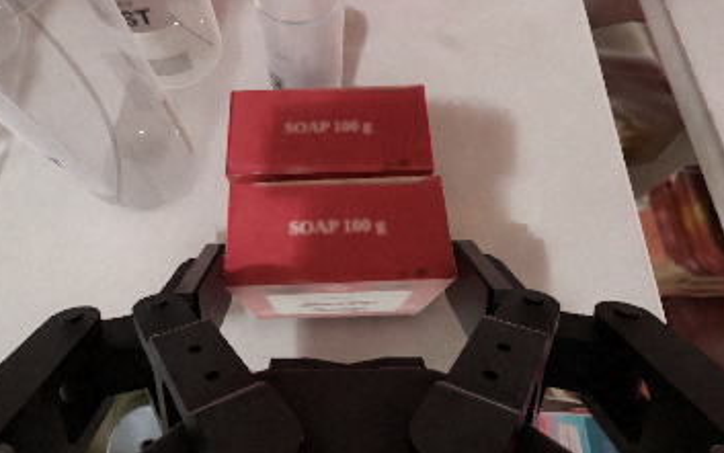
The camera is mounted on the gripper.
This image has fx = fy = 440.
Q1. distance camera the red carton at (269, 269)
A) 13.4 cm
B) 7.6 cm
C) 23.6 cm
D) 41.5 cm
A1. A

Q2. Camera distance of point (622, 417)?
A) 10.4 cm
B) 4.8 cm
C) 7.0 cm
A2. A

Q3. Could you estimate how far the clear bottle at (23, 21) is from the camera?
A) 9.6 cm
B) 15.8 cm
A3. A

